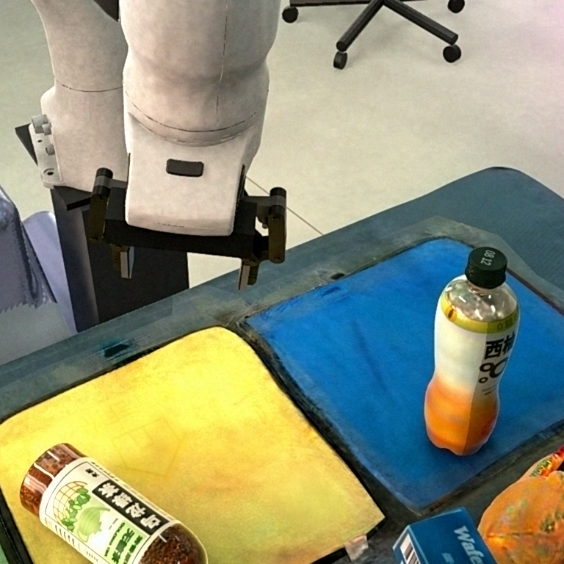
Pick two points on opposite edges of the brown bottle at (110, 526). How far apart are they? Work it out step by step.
Actual size ≈ 6.4 cm
Endpoints: (87, 558), (136, 491)
Size in pixels = √((136 - 87)² + (558 - 491)²) = 83 px
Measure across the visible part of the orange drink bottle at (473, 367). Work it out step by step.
Actual size ≈ 5.6 cm
Endpoints: (434, 359), (502, 373)
Size in pixels = √((502 - 434)² + (373 - 359)²) = 69 px
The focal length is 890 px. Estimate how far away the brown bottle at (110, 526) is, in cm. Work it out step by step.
Depth = focal length · actual size / size in pixels = 890 · 6.4 / 83 = 68.6 cm
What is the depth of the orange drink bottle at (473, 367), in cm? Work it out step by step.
Depth = focal length · actual size / size in pixels = 890 · 5.6 / 69 = 72.2 cm
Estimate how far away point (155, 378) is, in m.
0.883
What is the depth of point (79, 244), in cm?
117.4
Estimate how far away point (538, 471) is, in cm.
77.0
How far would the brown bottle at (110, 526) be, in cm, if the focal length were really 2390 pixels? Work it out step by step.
Depth = focal length · actual size / size in pixels = 2390 · 6.4 / 83 = 184.3 cm
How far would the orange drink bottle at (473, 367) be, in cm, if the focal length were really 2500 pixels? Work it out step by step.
Depth = focal length · actual size / size in pixels = 2500 · 5.6 / 69 = 202.9 cm
